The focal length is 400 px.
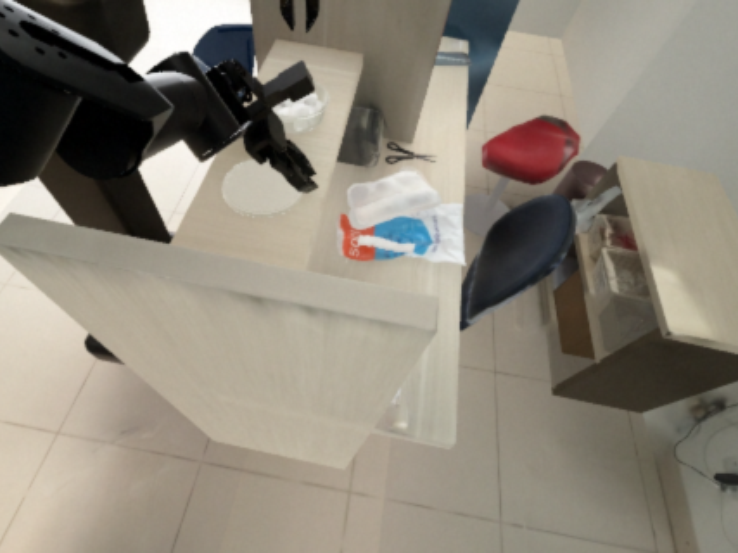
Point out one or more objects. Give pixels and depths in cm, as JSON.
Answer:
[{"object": "dark office chair", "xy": [541, 234], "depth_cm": 106.0}]

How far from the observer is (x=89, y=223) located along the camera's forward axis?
1.058m

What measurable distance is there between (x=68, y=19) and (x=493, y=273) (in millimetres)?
1027

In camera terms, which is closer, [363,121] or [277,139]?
[277,139]

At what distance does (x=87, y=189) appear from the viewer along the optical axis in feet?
3.059

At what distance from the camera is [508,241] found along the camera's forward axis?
1.196 metres

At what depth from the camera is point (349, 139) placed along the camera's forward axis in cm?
113.8

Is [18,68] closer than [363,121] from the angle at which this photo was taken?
Yes

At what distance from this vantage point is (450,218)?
1.129 meters

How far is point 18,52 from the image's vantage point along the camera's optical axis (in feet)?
0.778

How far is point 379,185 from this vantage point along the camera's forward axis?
112.2cm

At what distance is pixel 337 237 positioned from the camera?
3.425 ft

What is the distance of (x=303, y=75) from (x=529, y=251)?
0.726 metres

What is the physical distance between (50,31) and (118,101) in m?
0.059

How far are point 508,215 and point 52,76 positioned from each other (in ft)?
3.900

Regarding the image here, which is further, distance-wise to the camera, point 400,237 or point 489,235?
point 489,235

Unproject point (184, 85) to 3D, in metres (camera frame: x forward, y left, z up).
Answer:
(0.447, 0.214, 0.223)

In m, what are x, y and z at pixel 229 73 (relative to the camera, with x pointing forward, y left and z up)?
(0.556, 0.200, 0.292)
